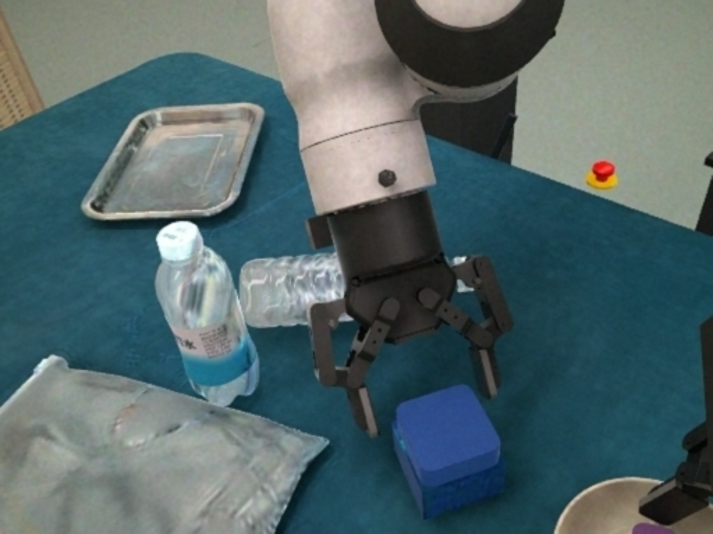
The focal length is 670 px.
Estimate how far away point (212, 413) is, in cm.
53.6
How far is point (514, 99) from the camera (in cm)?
108.1
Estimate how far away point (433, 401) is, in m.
0.49
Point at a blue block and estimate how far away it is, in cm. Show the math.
Location: (432, 463)
Edges: (429, 393), (468, 504)
Span in pixels = √((468 − 429)² + (504 − 393)²) = 118 px
Physical span ≈ 8.3 cm
Distance from the camera = focal length × physical span ÷ span in pixels = 670 × 8.3 ÷ 118 = 47.1 cm
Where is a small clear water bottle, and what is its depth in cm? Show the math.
Location: (191, 284)
Edges: (175, 336), (242, 314)
Span in pixels = √((242 − 175)² + (336 − 314)²) = 71 px
Physical span ≈ 5.3 cm
Distance from the camera = focal length × physical span ÷ span in pixels = 670 × 5.3 ÷ 71 = 50.0 cm
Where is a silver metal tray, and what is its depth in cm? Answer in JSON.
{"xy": [217, 153], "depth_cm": 87.6}
